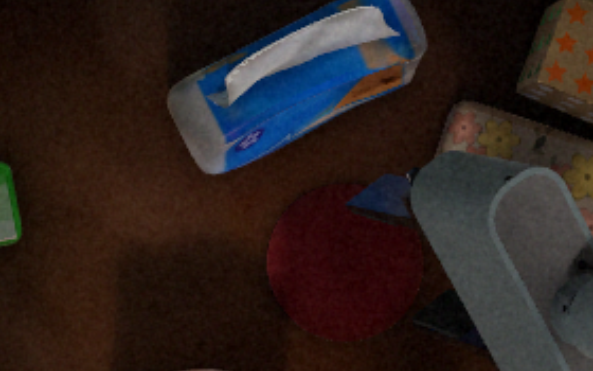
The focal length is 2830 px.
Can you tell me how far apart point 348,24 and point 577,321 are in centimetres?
26.1

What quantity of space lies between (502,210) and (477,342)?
0.523 ft

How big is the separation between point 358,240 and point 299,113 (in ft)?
0.288

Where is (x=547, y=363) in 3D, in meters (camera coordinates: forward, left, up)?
(1.419, -0.126, -0.089)

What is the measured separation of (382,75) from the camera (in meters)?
1.624

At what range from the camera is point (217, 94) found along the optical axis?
1564 mm

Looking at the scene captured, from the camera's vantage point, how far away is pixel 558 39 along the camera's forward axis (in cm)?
162.7

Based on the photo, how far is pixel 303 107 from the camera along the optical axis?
1.613m

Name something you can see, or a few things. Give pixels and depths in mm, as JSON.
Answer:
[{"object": "tissue pack", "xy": [337, 77], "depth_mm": 1572}, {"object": "small patterned cube", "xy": [585, 83], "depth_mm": 1627}, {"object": "red round coaster", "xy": [314, 240], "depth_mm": 1646}]

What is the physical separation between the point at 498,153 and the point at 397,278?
0.309ft

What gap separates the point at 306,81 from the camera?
1568mm

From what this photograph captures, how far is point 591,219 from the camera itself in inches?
65.23

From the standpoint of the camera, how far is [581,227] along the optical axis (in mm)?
1400

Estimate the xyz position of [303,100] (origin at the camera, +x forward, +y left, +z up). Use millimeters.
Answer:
(1571, -4, 47)

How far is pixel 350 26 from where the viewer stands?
5.095ft
